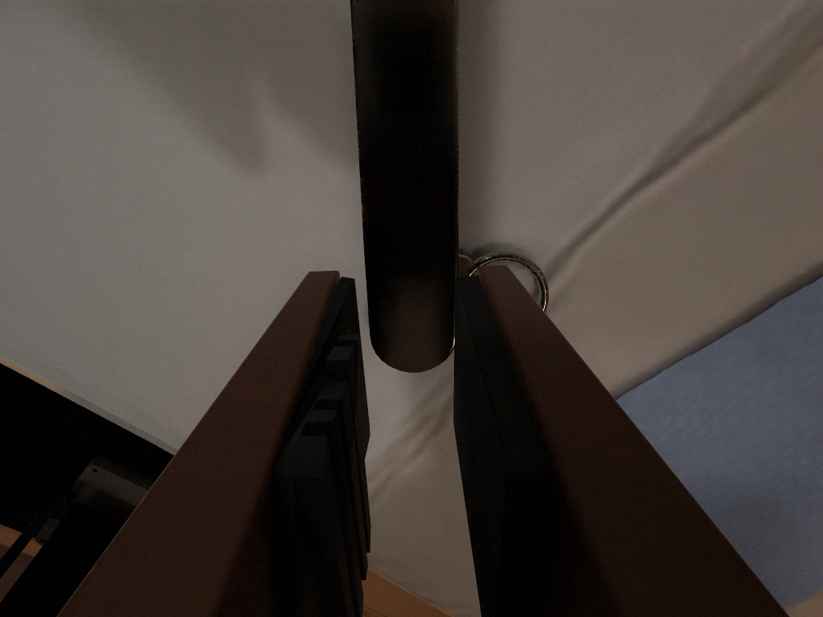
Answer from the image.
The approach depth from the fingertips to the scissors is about 4.8 cm.
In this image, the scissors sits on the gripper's right.
